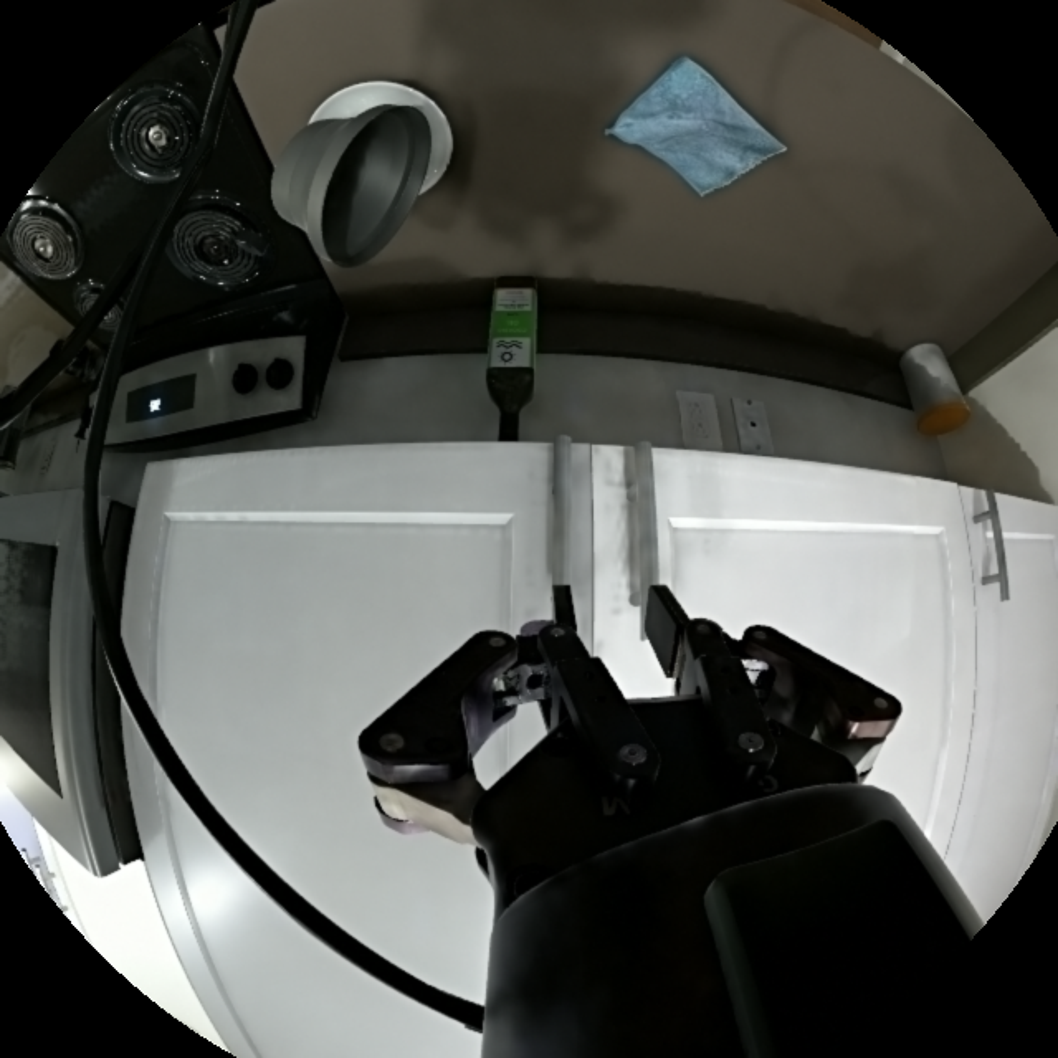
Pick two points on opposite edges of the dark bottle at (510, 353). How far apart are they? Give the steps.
Actual size ~ 7.2 cm
Edge pixels: (487, 353), (535, 354)
Size in pixels = sqrt((535 - 487)**2 + (354 - 353)**2) = 48 px
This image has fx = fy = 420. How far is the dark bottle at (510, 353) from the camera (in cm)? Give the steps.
Depth = focal length * actual size / size in pixels = 420 * 7.2 / 48 = 63.0 cm
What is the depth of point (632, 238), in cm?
53.6
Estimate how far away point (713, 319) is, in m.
0.701
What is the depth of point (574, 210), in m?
0.492
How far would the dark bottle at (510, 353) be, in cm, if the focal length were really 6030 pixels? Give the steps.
Depth = focal length * actual size / size in pixels = 6030 * 7.2 / 48 = 904.5 cm
